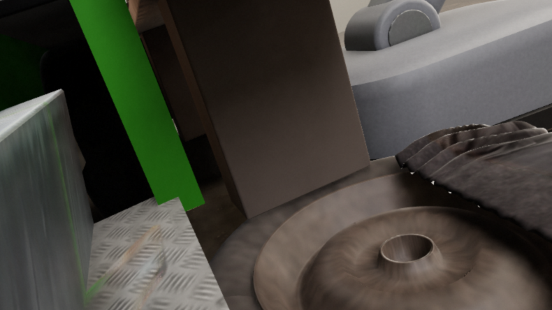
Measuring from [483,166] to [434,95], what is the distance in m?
0.253

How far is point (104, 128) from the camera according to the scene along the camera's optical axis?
2.787 feet

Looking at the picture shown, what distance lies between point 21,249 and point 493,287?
39.8 centimetres

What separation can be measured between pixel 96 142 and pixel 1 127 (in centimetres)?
62.4

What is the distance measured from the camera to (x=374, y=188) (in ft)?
2.123

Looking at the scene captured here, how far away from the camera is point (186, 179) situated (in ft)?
1.803

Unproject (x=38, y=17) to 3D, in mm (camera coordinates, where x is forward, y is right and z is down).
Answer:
(549, -333, -193)

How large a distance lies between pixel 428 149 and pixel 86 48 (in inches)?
30.01

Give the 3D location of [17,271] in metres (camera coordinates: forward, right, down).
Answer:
(0.203, -0.137, 0.062)

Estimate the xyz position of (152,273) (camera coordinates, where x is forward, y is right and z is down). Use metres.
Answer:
(0.403, -0.125, 0.120)

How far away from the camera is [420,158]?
0.603 metres

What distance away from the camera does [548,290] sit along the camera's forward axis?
0.417 metres

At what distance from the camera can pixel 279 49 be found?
58.6 centimetres

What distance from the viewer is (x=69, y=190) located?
410mm

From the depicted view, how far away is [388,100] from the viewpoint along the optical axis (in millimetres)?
762

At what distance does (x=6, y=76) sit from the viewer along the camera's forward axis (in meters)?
1.964

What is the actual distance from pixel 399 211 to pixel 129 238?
0.357 metres
